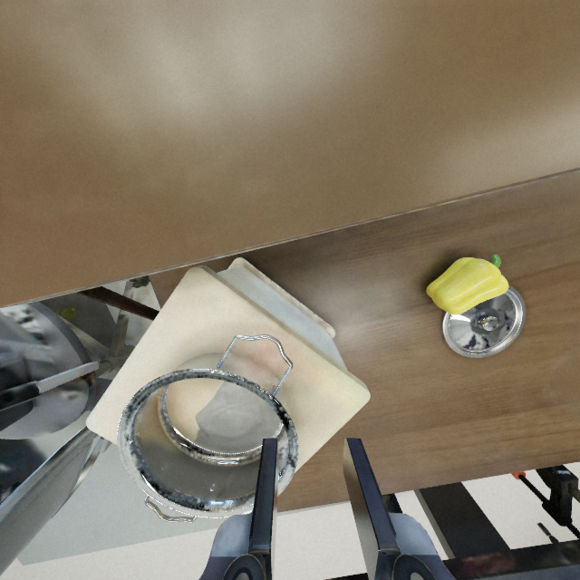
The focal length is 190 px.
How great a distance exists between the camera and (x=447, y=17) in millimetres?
78

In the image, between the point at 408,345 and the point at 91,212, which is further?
the point at 408,345

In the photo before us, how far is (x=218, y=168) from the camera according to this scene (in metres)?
0.089

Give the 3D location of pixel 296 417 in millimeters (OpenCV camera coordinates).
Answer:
(5, 92, 138)

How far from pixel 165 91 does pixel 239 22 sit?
4.1 cm

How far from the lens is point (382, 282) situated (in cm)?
23.1

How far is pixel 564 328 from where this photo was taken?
0.241m

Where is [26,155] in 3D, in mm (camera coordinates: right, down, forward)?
(-122, -62, 89)

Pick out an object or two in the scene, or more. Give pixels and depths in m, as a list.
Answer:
- silver pot (177, 476): 0.124 m
- yellow bell pepper (464, 287): 0.193 m

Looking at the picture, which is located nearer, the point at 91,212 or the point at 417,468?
the point at 91,212

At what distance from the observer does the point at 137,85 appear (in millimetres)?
83

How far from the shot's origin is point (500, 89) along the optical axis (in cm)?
8.3

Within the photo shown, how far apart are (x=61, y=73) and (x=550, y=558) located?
614 mm

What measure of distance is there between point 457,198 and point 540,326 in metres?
0.292

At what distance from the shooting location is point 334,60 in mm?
81

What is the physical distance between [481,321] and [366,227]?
0.183 m

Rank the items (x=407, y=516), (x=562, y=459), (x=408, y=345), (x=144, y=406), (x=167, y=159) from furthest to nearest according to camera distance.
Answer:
(x=562, y=459), (x=408, y=345), (x=144, y=406), (x=167, y=159), (x=407, y=516)

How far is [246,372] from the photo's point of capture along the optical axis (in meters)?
0.109
